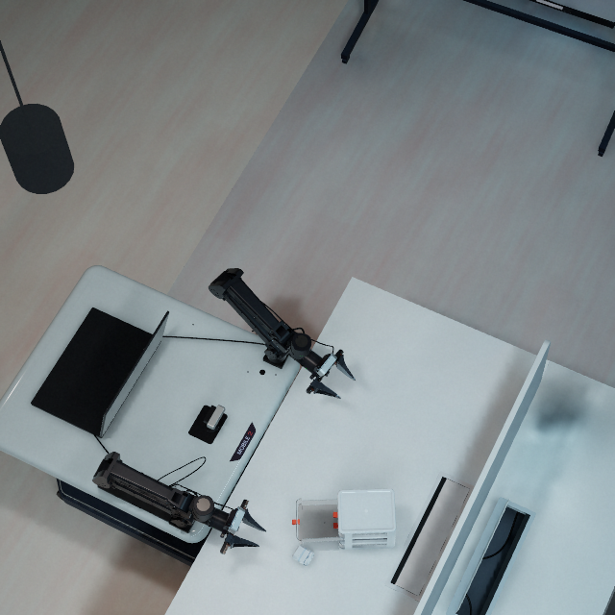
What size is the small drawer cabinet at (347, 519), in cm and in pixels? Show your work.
Physical size ≈ 31.4 cm
Edges: (292, 521), (395, 518)
Size in pixels = √((395 - 292)² + (521 - 518)²) = 103 px
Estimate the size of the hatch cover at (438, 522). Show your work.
Physical size ≈ 36.3 cm
Edges: (406, 589), (458, 484)
Size in pixels = √((458 - 406)² + (589 - 484)²) = 117 px
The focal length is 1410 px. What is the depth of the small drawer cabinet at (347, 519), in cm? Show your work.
Distance from the camera = focal length · physical size / size in pixels = 1410 · 31.4 / 103 = 429.8 cm
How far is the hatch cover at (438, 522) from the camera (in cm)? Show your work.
Distance from the camera = focal length · physical size / size in pixels = 1410 · 36.3 / 117 = 437.5 cm
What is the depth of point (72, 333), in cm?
453.7
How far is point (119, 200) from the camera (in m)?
5.646
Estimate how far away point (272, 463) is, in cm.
431.3
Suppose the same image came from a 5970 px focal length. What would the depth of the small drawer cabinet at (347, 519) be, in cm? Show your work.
Distance from the camera = focal length · physical size / size in pixels = 5970 · 31.4 / 103 = 1820.0 cm
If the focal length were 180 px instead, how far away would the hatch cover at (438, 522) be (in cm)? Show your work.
Distance from the camera = focal length · physical size / size in pixels = 180 · 36.3 / 117 = 55.8 cm
